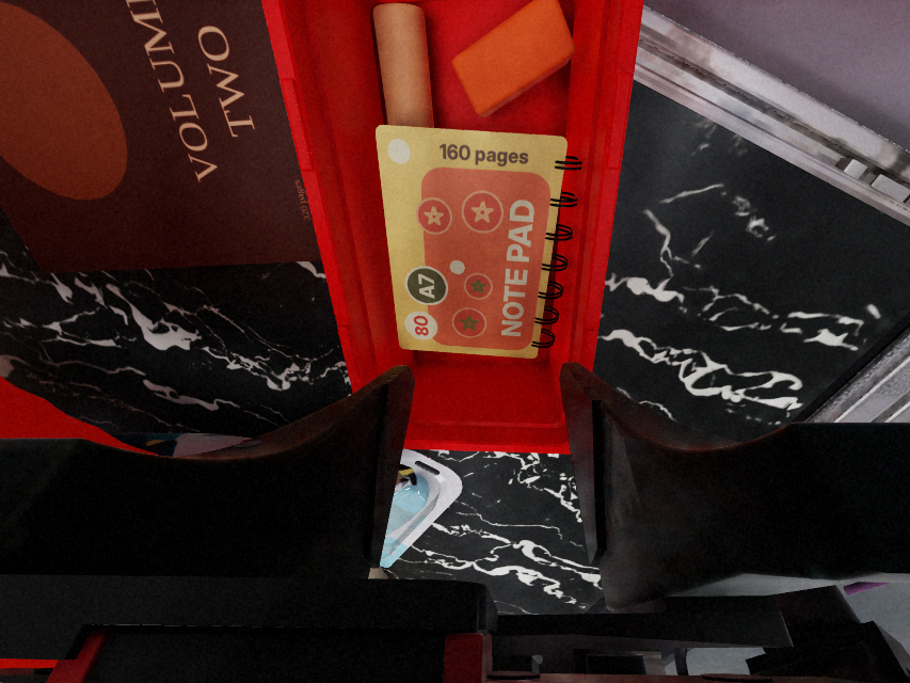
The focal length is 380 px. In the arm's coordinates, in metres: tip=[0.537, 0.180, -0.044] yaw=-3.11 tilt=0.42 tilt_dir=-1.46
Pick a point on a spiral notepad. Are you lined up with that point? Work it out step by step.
Spiral notepad: pixel (447, 228)
Spot straight below the gripper: (492, 305)
Offset right in the image: about -0.019 m
Offset up in the image: about 0.039 m
Image right, in the arm's axes = (cos(yaw), sin(yaw)) = (cos(-3.11), sin(-3.11)) = (-1.000, -0.032)
Image up, in the arm's axes = (-sin(yaw), cos(yaw)) = (0.032, -1.000)
Move = offset right * image right + offset up * image up = -0.019 * (-1.000, -0.032) + 0.039 * (0.032, -1.000) = (0.020, -0.038) m
New position = tip + move = (0.537, 0.180) + (0.020, -0.038) = (0.557, 0.142) m
Length of the move = sqrt(0.020^2 + (-0.038)^2) = 0.043 m
Lined up (within 0.02 m)? 0.043 >= 0.02, so no
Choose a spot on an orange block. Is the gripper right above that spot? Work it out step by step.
Orange block: pixel (530, 62)
Spot straight below the gripper: (492, 305)
Offset right in the image: about 0.018 m
Offset up in the image: about 0.098 m
Image right, in the arm's axes = (cos(yaw), sin(yaw)) = (cos(-3.11), sin(-3.11)) = (-1.000, -0.032)
Image up, in the arm's axes = (-sin(yaw), cos(yaw)) = (0.032, -1.000)
Move = offset right * image right + offset up * image up = 0.018 * (-1.000, -0.032) + 0.098 * (0.032, -1.000) = (-0.015, -0.099) m
New position = tip + move = (0.537, 0.180) + (-0.015, -0.099) = (0.522, 0.081) m
Length of the move = sqrt((-0.015)^2 + (-0.099)^2) = 0.100 m
Lined up (within 0.02 m)? 0.100 >= 0.02, so no
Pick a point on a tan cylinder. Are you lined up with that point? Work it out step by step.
Tan cylinder: pixel (404, 110)
Spot straight below the gripper: (492, 305)
Offset right in the image: about -0.036 m
Offset up in the image: about 0.085 m
Image right, in the arm's axes = (cos(yaw), sin(yaw)) = (cos(-3.11), sin(-3.11)) = (-1.000, -0.032)
Image up, in the arm's axes = (-sin(yaw), cos(yaw)) = (0.032, -1.000)
Move = offset right * image right + offset up * image up = -0.036 * (-1.000, -0.032) + 0.085 * (0.032, -1.000) = (0.039, -0.084) m
New position = tip + move = (0.537, 0.180) + (0.039, -0.084) = (0.576, 0.096) m
Length of the move = sqrt(0.039^2 + (-0.084)^2) = 0.093 m
Lined up (within 0.02 m)? 0.093 >= 0.02, so no
